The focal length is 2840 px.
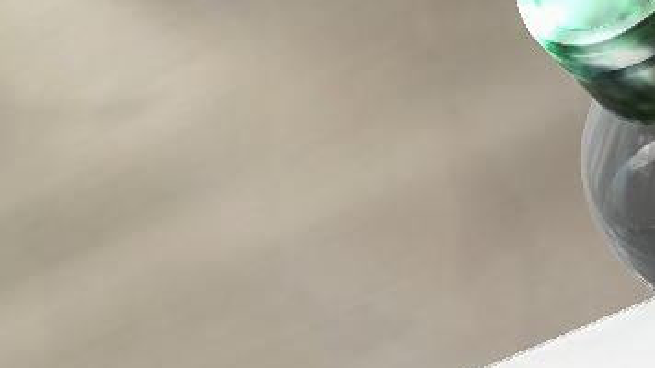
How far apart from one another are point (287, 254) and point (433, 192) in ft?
0.431

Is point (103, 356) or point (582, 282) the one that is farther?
point (103, 356)

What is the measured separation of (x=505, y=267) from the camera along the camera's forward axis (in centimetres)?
200.7

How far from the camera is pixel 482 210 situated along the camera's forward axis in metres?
2.048

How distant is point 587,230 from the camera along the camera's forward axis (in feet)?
6.489

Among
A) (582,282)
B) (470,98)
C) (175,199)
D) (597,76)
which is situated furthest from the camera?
(175,199)

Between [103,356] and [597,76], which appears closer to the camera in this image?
[597,76]

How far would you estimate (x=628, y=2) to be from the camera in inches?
14.56

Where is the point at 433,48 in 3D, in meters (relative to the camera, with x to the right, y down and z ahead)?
(0.081, -0.103, 2.168)

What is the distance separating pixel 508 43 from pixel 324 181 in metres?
0.177

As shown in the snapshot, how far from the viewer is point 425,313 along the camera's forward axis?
6.658 feet

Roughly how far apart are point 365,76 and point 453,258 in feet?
0.712

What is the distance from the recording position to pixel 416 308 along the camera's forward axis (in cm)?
203.8

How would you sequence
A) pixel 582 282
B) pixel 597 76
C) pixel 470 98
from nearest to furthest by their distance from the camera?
pixel 597 76
pixel 582 282
pixel 470 98

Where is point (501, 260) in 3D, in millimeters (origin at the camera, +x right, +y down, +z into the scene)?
(123, 54, 2012)

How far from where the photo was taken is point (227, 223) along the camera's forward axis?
7.235ft

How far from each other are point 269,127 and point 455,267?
263mm

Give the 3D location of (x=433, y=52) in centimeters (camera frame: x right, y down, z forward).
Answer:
(8.1, -10.0, 216.6)

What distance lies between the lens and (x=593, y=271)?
6.416ft

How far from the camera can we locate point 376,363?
2.033 meters

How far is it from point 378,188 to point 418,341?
0.153 m

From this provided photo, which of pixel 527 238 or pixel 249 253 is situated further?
pixel 249 253

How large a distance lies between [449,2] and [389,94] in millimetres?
86
